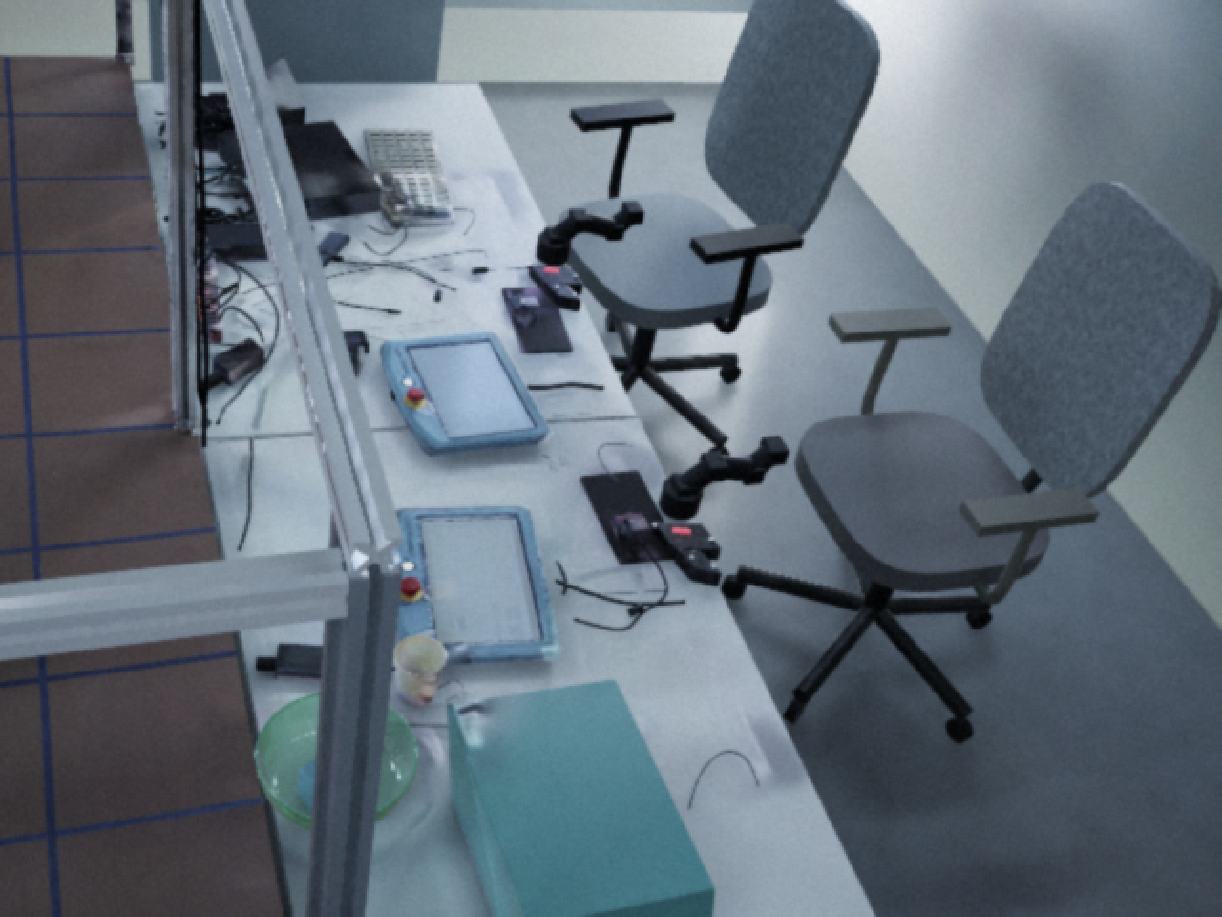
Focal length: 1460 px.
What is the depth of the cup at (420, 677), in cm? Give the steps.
True size ≈ 9.6 cm
Edges: (420, 636), (420, 706)
Size in the image = 706 - 636 = 70 px
Depth = focal length * true size / size in the image = 1460 * 9.6 / 70 = 200.2 cm
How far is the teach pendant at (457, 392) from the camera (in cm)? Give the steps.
True size ≈ 24.1 cm
Edges: (393, 401), (526, 384)
Size in the image = sqrt((526 - 393)^2 + (401 - 384)^2) = 134 px
Depth = focal length * true size / size in the image = 1460 * 24.1 / 134 = 262.6 cm
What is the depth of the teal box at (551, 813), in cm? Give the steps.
True size ≈ 27.1 cm
Edges: (462, 827), (669, 796)
Size in the image = sqrt((669 - 462)^2 + (827 - 796)^2) = 209 px
Depth = focal length * true size / size in the image = 1460 * 27.1 / 209 = 189.3 cm
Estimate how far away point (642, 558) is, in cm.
232.9
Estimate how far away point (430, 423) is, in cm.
244.2
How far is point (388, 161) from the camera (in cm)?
309.4
